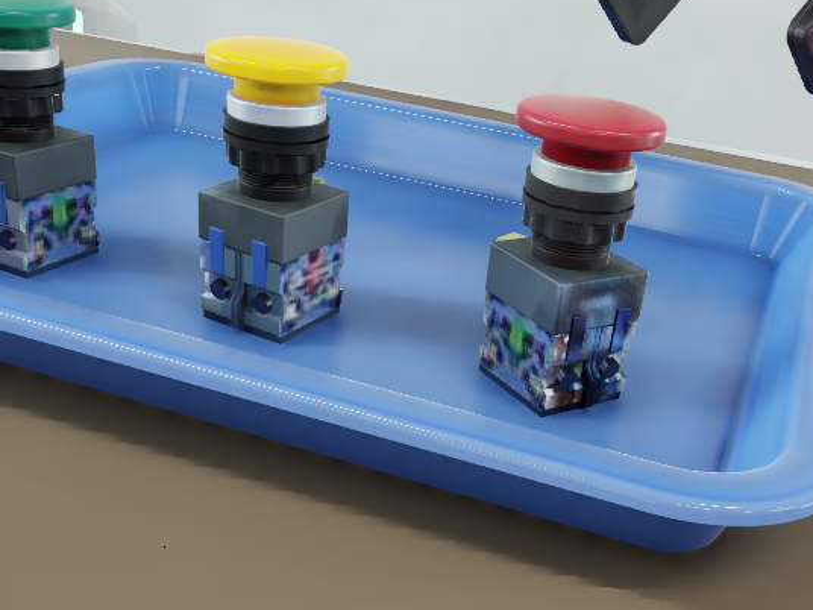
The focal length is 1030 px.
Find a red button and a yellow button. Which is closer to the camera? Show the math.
Red button: pixel (589, 182), depth ≈ 25.0 cm
Yellow button: pixel (279, 261), depth ≈ 28.1 cm
Compare the depths: 25.0 < 28.1
Closer to the camera: red button
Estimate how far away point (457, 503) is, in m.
0.240
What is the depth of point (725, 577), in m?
0.227
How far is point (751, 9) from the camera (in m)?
1.084
